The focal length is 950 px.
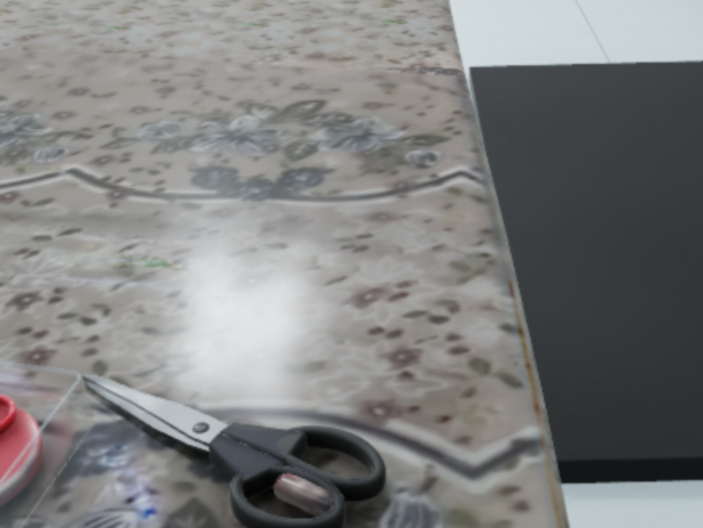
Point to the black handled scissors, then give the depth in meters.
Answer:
[276, 461], 0.278 meters

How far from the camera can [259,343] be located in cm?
33.9

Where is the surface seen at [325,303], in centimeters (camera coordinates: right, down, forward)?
(-0.9, 1.4, 35.7)

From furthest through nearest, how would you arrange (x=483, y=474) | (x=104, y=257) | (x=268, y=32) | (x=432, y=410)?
(x=268, y=32), (x=104, y=257), (x=432, y=410), (x=483, y=474)

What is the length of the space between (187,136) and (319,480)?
0.26m

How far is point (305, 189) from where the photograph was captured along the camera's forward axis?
43.3 cm

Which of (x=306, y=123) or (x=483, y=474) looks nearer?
(x=483, y=474)

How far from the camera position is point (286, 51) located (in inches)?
22.94

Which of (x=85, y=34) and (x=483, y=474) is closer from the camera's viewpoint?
(x=483, y=474)

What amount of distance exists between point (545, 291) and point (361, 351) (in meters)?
1.20

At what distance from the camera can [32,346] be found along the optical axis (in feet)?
1.13

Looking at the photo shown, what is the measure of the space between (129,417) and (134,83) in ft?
0.94

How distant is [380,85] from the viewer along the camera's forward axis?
20.92 inches

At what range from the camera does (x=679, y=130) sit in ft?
6.38

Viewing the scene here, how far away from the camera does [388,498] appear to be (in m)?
0.28

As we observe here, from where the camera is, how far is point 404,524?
0.27 meters

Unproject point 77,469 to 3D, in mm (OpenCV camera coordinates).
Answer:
(-81, 61, 293)

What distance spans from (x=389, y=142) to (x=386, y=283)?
12.3 centimetres
